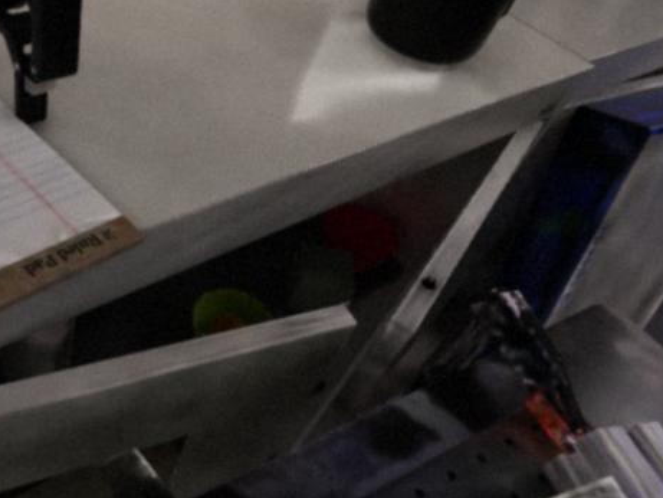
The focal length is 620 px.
(1) what is distance of the spot at pixel (276, 138) to the camera
Solution: 49.1 centimetres
(2) Distance of the tall box at (659, 189) relative to the spot at pixel (538, 161)?
Solution: 15.4 centimetres
(3) Need the closer of the tall box at (659, 189) and the spot at pixel (311, 456) to the camera.
Solution: The spot at pixel (311, 456)
(4) Relative to the camera, is the spot at pixel (632, 29) farther off than the spot at pixel (51, 360)?
Solution: Yes
(5) I want to know how far the spot at pixel (538, 161) is from the camera.
Solution: 96.3 centimetres
(6) Is the spot at pixel (207, 66) more distant from the camera than 100 centimetres?
Solution: No
(7) i need the depth for the spot at pixel (261, 49)
Solution: 59.0 centimetres
(8) Measure the straight-line distance from the spot at pixel (207, 66) to the spot at pixel (632, 29).
Solution: 61.8 centimetres
